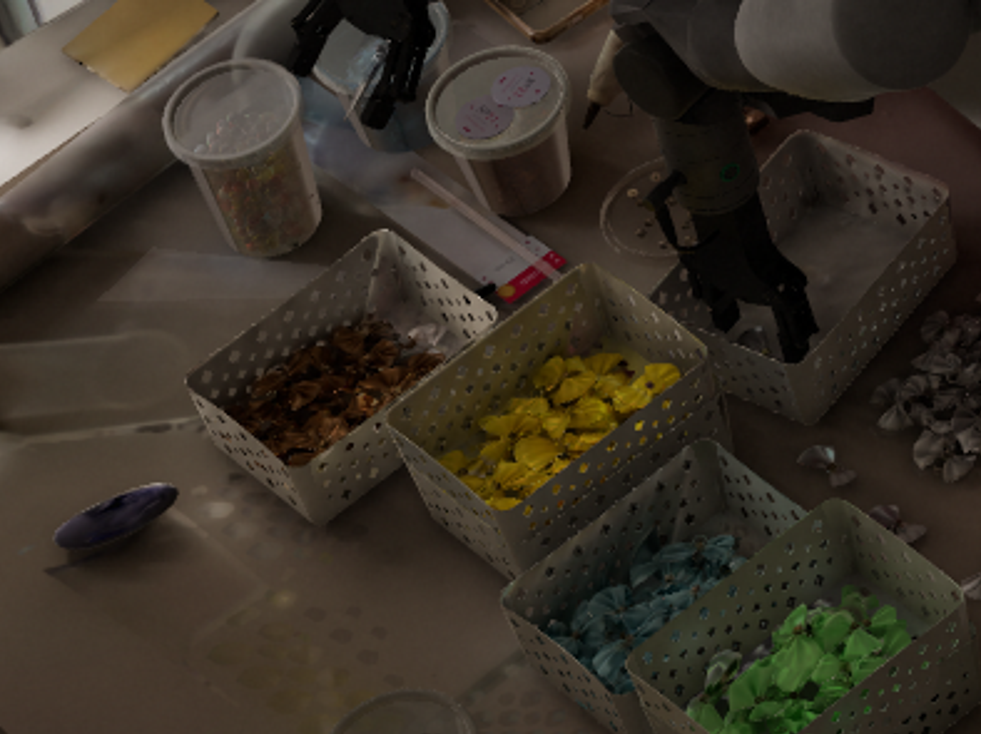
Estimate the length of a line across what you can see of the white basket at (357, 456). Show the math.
True span ≈ 19.2 cm
Edge pixels: (237, 462), (465, 286)
Span in the image = √((465 − 237)² + (462 − 286)²) = 288 px
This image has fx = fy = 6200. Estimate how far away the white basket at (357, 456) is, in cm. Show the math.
Distance from the camera = focal length × true span / span in the image = 6200 × 19.2 / 288 = 413.3 cm
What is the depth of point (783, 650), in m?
3.853
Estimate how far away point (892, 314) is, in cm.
407.4
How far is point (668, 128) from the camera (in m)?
3.901
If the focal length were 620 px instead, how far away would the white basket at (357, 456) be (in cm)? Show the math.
Distance from the camera = focal length × true span / span in the image = 620 × 19.2 / 288 = 41.3 cm
